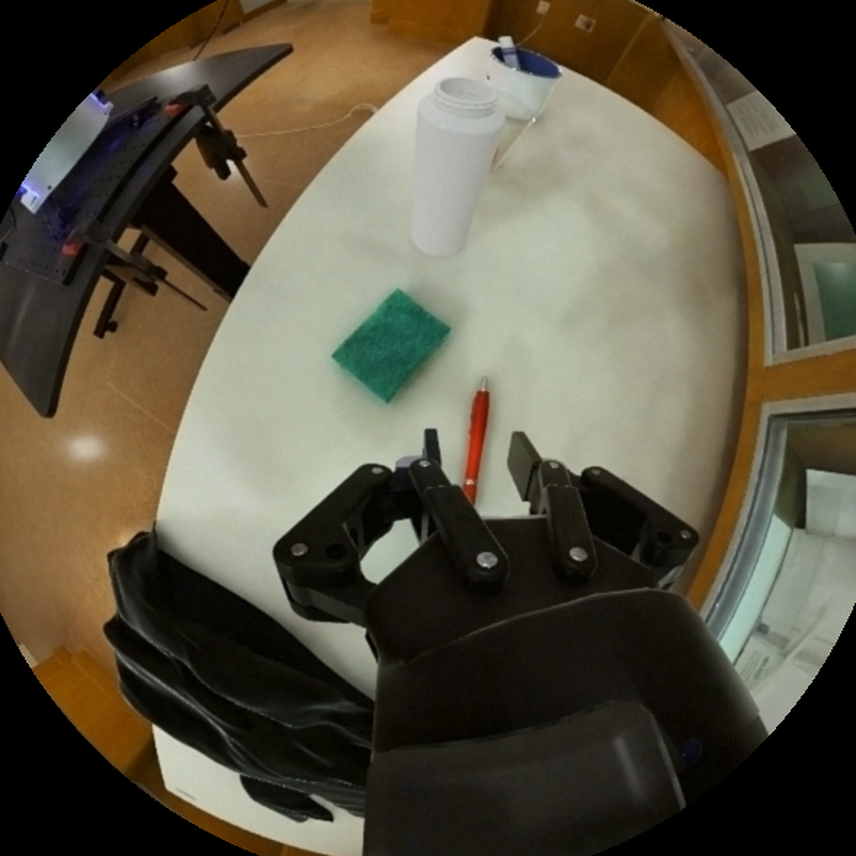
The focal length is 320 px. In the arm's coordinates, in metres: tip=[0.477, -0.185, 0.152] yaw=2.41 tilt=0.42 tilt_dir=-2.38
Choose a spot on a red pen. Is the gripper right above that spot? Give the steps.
Red pen: at (477, 438)
Where the gripper would land: (448, 440)
Gap right in the image ≈ 0.022 m
Gap up in the image ≈ 0.002 m
Image right, in the arm's axes = (cos(yaw), sin(yaw)) = (cos(2.41), sin(2.41)) = (-0.744, 0.668)
Image up, in the arm's axes = (-sin(yaw), cos(yaw)) = (-0.668, -0.744)
Move = gap right × image right + gap up × image up = 0.022 × (-0.744, 0.668) + 0.002 × (-0.668, -0.744) = (-0.018, 0.013) m
Goal = tip + move = (0.477, -0.185) + (-0.018, 0.013) = (0.459, -0.172) m
Distance to move = √((-0.018)² + 0.013²) = 0.022 m
Lined up (within 0.02 m)? 0.022 ≥ 0.02, so no
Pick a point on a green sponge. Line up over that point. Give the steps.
Green sponge: at (390, 334)
Where the gripper would land: (448, 440)
Gap right in the image ≈ -0.052 m
Gap up in the image ≈ 0.081 m
Image right, in the arm's axes = (cos(yaw), sin(yaw)) = (cos(2.41), sin(2.41)) = (-0.744, 0.668)
Image up, in the arm's axes = (-sin(yaw), cos(yaw)) = (-0.668, -0.744)
Move = gap right × image right + gap up × image up = -0.052 × (-0.744, 0.668) + 0.081 × (-0.668, -0.744) = (-0.015, -0.095) m
Goal = tip + move = (0.477, -0.185) + (-0.015, -0.095) = (0.462, -0.280) m
Distance to move = √((-0.015)² + (-0.095)²) = 0.096 m
Already lined up (within 0.02 m)? 0.096 ≥ 0.02, so no
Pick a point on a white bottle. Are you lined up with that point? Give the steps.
White bottle: at (455, 169)
Where the gripper would land: (448, 440)
Gap right in the image ≈ -0.014 m, ignoring height (the point only appears right of the landing spot because of the viewpoint)
Gap up in the image ≈ 0.168 m
Image right, in the arm's axes = (cos(yaw), sin(yaw)) = (cos(2.41), sin(2.41)) = (-0.744, 0.668)
Image up, in the arm's axes = (-sin(yaw), cos(yaw)) = (-0.668, -0.744)
Move = gap right × image right + gap up × image up = -0.014 × (-0.744, 0.668) + 0.168 × (-0.668, -0.744) = (-0.102, -0.134) m
Goal = tip + move = (0.477, -0.185) + (-0.102, -0.134) = (0.375, -0.319) m
Distance to move = √((-0.102)² + (-0.134)²) = 0.168 m
Lined up (within 0.02 m)? 0.168 ≥ 0.02, so no
